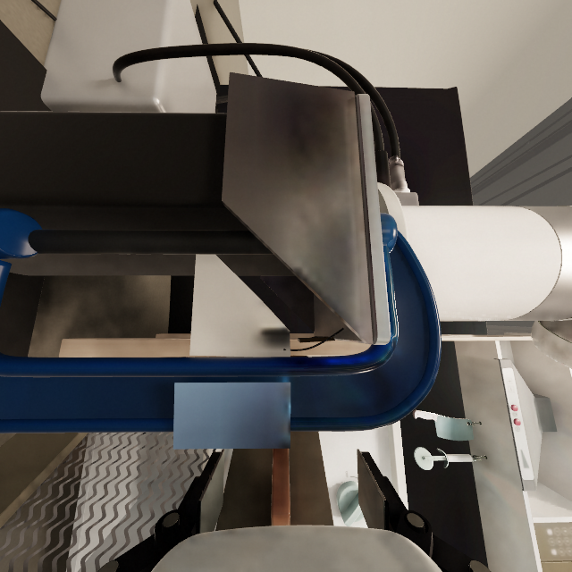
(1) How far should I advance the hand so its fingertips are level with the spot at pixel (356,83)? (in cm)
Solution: Around 0.7cm
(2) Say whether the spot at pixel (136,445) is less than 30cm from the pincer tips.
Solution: Yes
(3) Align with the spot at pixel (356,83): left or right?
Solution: Right
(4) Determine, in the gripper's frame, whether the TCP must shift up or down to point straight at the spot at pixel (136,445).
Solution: Down
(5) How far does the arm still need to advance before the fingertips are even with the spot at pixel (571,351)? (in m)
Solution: Around 0.049m
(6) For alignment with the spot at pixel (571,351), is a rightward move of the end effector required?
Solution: Yes
